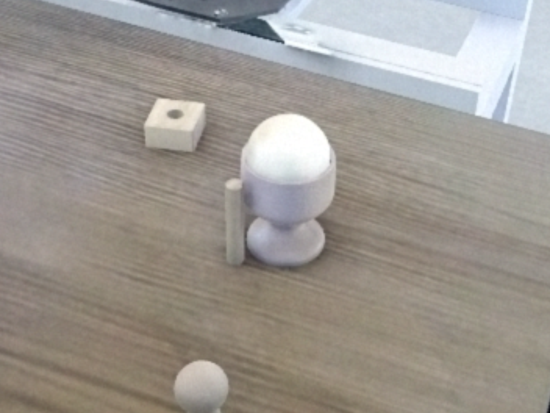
> Depth reading at the thin wooden peg located at (238,196) in mm? Use a full sentence.
From the look of it, the thin wooden peg located at (238,196) is 454 millimeters from the camera.
> For this image, determine the depth of the small wooden block located at (163,121). Answer in mm. Use a full sentence.
Seen from the camera, the small wooden block located at (163,121) lies at a depth of 554 millimeters.
> What's the z-distance of the wooden egg cup located at (291,243) from the camera in mm? Use a full sentence.
The wooden egg cup located at (291,243) sits 483 millimeters from the camera.
> Estimate how far from the lens the wooden ball located at (275,146) is. Answer in mm. Use a full sentence.
The camera is separated from the wooden ball located at (275,146) by 443 millimeters.
> Depth-wise, the surface at (527,13) or the surface at (119,241): which comes first? Use a full sentence.
Of the surface at (527,13) and the surface at (119,241), the one in front from the camera's view is the surface at (119,241).
> Of the surface at (327,305) and the surface at (405,113), which is a longer way from the camera? Use a full sentence.
Between the surface at (327,305) and the surface at (405,113), the one lying at greater depth is the surface at (405,113).
